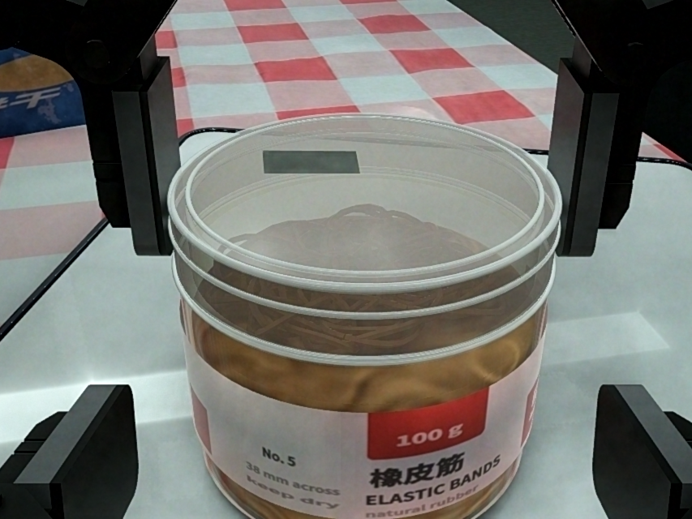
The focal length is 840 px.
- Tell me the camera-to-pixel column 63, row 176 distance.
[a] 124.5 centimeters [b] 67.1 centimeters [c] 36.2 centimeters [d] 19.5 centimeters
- c
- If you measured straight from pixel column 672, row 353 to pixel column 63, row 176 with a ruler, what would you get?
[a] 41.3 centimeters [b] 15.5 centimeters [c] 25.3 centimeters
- c
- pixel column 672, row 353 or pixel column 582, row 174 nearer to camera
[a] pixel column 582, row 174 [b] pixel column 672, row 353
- a
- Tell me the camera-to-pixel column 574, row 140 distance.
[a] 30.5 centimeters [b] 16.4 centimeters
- b
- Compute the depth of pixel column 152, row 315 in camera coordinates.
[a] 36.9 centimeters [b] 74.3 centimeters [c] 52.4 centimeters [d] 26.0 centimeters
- d
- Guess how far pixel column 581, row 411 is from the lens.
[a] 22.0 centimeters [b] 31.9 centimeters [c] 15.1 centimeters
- a
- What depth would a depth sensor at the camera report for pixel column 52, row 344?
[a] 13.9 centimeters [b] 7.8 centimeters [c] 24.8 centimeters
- c
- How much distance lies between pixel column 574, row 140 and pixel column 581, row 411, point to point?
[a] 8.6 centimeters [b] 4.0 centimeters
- a
